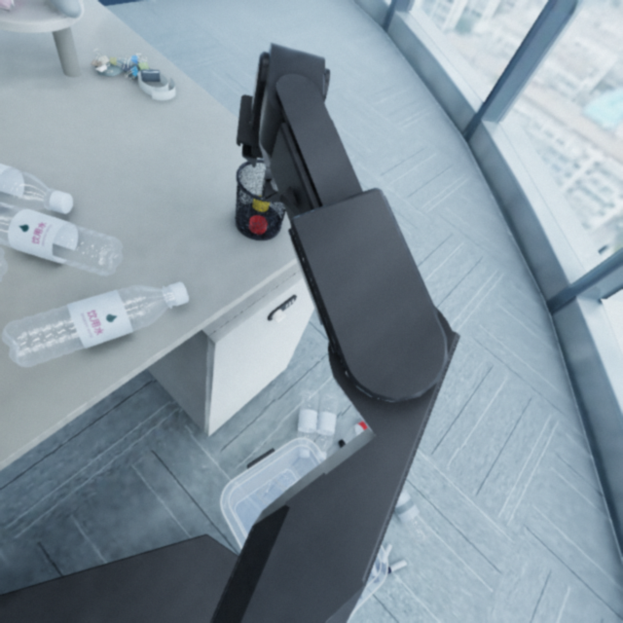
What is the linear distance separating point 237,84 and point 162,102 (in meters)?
1.632

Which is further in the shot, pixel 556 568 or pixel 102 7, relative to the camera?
pixel 556 568

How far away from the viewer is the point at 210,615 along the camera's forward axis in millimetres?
794

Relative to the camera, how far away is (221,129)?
80.0 centimetres

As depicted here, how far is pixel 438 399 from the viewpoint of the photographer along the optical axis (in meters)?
1.458

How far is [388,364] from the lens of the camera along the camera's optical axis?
11.28 inches

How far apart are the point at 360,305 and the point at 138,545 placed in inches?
42.04

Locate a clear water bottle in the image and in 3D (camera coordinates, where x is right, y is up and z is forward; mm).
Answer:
(52,343), at (-303, -37, 457)

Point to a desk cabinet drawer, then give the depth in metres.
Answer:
(230, 360), 0.772 metres

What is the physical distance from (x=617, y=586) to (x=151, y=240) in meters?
1.717

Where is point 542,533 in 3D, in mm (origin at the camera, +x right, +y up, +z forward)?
(763, -734, 1291)

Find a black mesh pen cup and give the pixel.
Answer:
(245, 230)

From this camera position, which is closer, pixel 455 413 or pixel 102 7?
pixel 102 7

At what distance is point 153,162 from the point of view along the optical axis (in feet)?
2.325

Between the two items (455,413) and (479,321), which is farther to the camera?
(479,321)

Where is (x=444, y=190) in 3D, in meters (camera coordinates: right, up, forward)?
(0.728, 0.664, 2.142)

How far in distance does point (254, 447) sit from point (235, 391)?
306 mm

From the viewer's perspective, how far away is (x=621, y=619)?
1212 millimetres

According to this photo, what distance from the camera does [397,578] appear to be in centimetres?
112.3

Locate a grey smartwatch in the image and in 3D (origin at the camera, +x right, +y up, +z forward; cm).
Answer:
(146, 75), at (-34.1, 48.8, 80.9)

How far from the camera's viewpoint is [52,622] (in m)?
0.734
